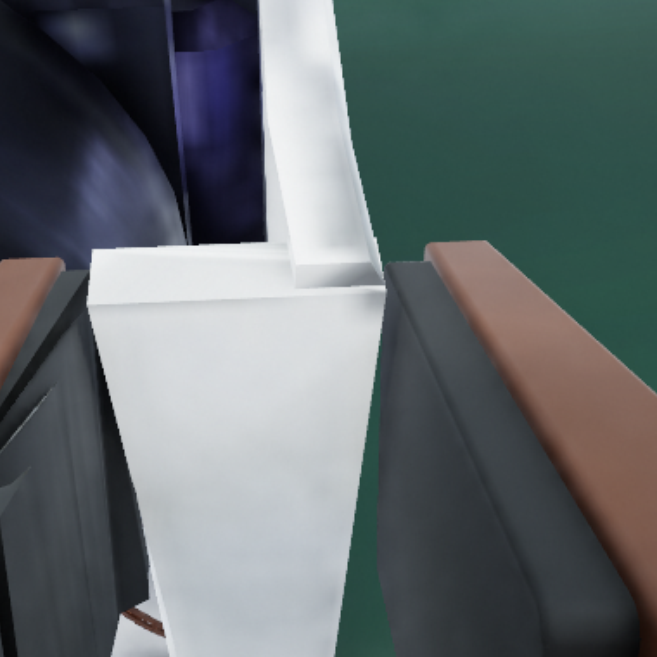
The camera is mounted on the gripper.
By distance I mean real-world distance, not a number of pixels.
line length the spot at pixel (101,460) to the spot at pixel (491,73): 9.7 inches.
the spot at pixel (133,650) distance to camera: 5.5 inches.
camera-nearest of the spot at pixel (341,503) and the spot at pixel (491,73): The spot at pixel (341,503).
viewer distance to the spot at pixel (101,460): 2.3 inches.
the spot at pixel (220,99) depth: 3.9 inches.
